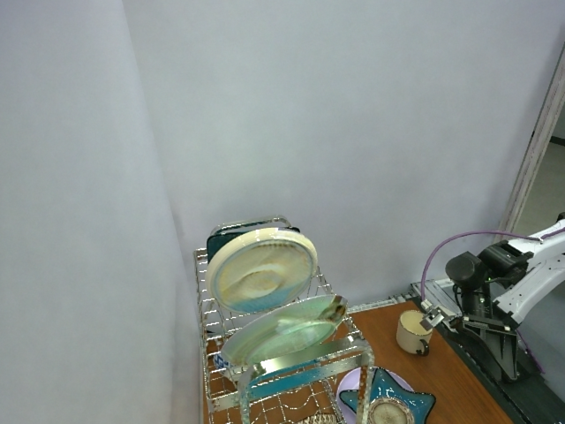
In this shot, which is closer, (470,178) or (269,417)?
(269,417)

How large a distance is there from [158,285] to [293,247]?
0.243 m

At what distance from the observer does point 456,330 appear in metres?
0.952

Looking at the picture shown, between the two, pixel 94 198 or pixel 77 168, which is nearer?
pixel 77 168

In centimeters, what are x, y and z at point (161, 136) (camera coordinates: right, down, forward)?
(-27.2, -16.9, 70.0)

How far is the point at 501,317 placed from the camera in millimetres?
784

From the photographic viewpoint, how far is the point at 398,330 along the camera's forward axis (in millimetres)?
897

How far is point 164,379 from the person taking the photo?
1.618ft

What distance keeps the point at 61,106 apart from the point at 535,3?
3.369 feet

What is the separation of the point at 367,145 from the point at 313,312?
561 mm

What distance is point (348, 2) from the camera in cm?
66.3

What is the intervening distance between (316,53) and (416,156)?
1.335 feet

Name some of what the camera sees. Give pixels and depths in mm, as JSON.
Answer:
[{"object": "metal dish rack", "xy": [359, 342], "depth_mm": 442}, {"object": "cream mug", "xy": [412, 344], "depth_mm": 863}]

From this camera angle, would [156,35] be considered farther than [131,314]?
Yes

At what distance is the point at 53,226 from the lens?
0.237 m

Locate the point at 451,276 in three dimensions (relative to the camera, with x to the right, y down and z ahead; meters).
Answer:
(0.357, 0.135, 0.659)

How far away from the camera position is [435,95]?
810 mm

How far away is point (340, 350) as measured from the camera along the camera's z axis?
42.9cm
